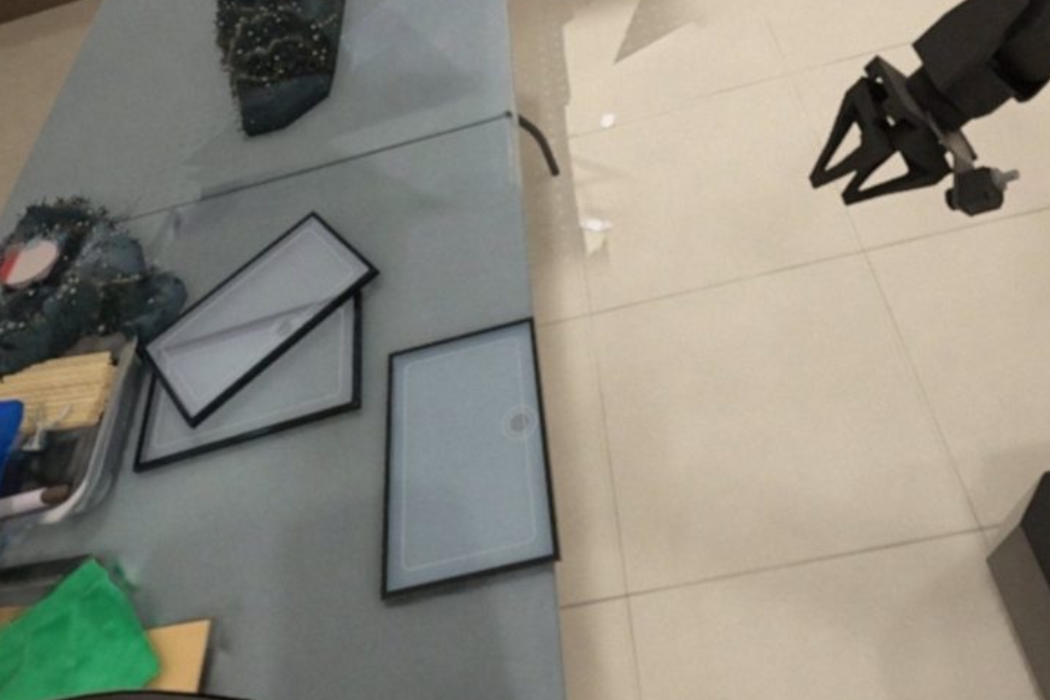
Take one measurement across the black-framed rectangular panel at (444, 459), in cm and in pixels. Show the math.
True span: about 15.4 cm
Edges: (384, 466), (550, 448)
Apparent span = sqrt((550 - 384)^2 + (466 - 448)^2) = 167 px
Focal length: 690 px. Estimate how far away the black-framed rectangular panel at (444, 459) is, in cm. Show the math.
Depth = focal length * true span / apparent span = 690 * 15.4 / 167 = 63.6 cm
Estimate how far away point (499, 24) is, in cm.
96.0
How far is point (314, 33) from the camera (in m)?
0.98
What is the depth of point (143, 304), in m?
0.76
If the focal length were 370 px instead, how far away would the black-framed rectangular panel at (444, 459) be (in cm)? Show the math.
Depth = focal length * true span / apparent span = 370 * 15.4 / 167 = 34.1 cm
